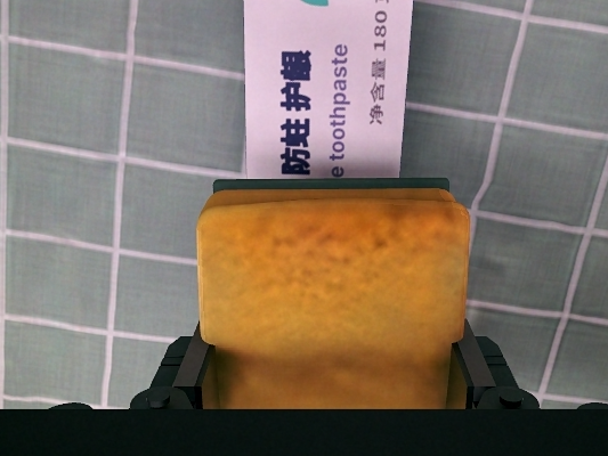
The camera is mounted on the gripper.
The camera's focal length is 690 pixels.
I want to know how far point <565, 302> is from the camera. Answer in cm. 28.5 centimeters.
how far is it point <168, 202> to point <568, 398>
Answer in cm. 19.3 centimeters.
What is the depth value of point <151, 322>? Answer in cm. 29.5 centimeters.
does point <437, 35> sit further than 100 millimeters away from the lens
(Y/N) Y.
